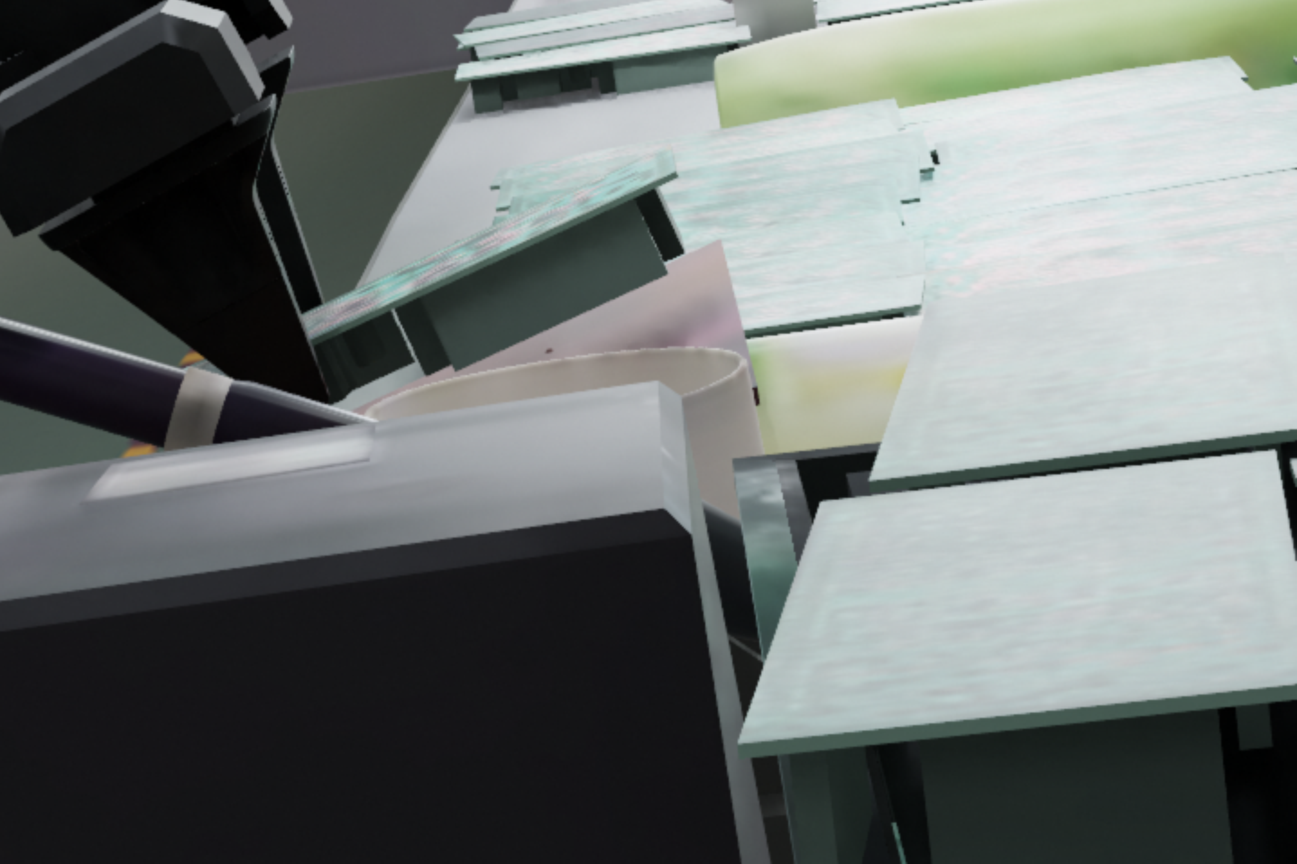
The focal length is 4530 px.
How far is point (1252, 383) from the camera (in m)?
0.590
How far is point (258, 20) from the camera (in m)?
1.124
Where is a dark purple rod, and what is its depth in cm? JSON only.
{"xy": [206, 417], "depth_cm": 82.8}
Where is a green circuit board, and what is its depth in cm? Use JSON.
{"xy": [522, 302], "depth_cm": 104.7}
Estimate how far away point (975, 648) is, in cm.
46.3
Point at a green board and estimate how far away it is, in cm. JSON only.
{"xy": [1083, 675], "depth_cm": 44.6}
